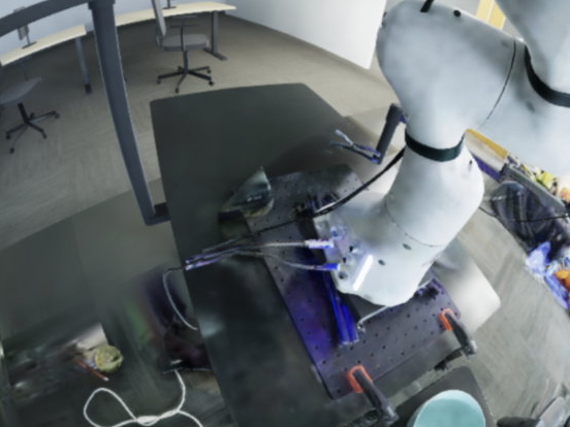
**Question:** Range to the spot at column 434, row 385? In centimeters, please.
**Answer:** 44.0

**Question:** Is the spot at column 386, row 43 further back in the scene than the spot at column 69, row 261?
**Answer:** No

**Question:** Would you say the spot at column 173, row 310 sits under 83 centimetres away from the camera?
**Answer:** No

